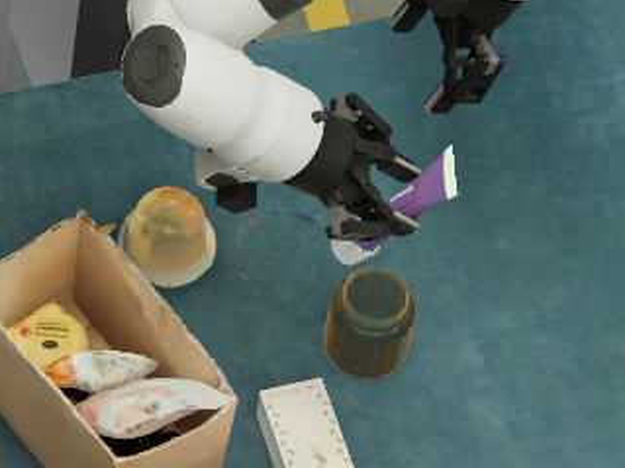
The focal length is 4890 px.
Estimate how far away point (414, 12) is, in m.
4.475
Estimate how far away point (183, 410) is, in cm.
431.7
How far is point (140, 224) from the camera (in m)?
4.530
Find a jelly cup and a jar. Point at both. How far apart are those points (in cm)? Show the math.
Jelly cup: pixel (161, 247), depth ~ 452.3 cm
Jar: pixel (371, 349), depth ~ 446.6 cm
Offset in the image plane ~ 20.9 cm
Depth offset = 452.3 - 446.6 = 5.7 cm
Total distance = sqrt(offset in the image plane**2 + depth offset**2) = sqrt(20.9**2 + 5.7**2) = 21.7 cm
